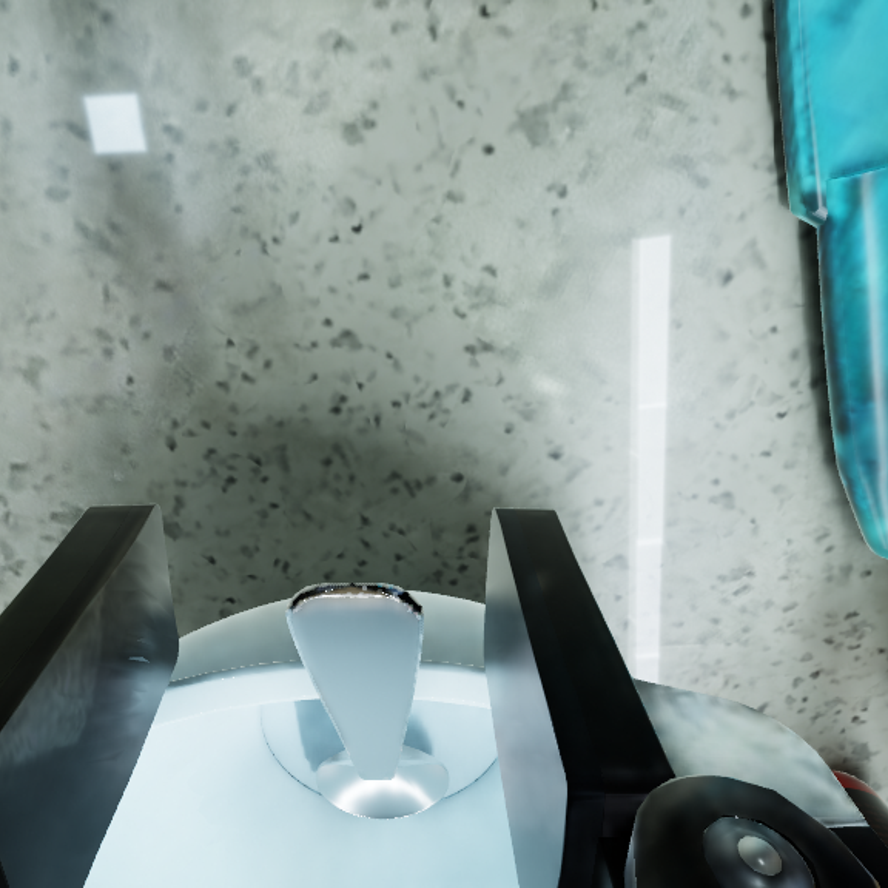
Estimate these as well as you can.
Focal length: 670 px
Along the direction of approach, how far does the teal knife at (857, 241) lie ahead of the tips? In inches, please. -> 3.0 inches
Must the jaws be moved left so they line up with the teal knife at (857, 241)? Reply YES or NO. -> NO
